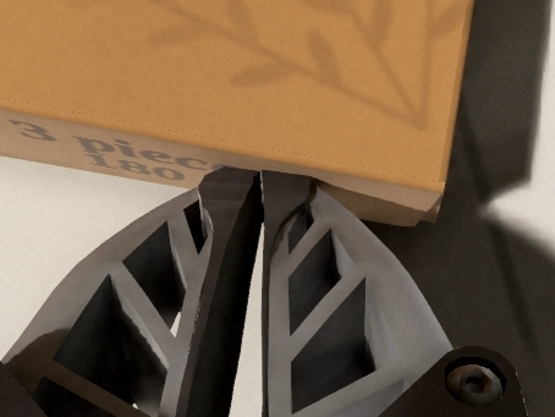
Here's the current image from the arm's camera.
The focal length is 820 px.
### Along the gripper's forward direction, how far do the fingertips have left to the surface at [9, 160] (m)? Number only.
0.029

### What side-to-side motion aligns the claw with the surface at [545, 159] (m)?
right by 0.057

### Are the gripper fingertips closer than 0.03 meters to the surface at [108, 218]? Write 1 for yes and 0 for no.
0

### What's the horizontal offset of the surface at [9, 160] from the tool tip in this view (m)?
left by 0.056

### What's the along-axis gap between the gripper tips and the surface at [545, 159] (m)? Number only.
0.030

